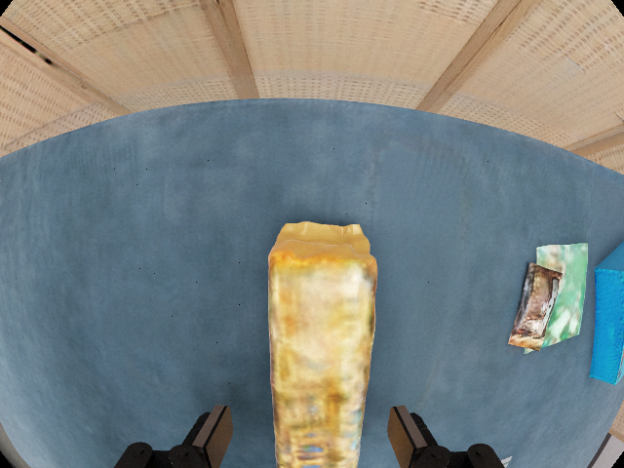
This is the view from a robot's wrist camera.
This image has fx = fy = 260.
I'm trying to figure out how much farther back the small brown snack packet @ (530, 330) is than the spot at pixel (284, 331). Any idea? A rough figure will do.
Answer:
0.04 meters
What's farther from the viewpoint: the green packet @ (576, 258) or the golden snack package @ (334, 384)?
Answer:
the green packet
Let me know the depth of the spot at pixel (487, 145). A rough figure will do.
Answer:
0.17 meters
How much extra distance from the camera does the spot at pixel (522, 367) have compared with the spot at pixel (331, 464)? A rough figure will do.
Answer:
0.05 meters
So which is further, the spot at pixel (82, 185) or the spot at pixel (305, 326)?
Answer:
the spot at pixel (82, 185)
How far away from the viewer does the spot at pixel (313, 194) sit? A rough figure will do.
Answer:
0.17 meters
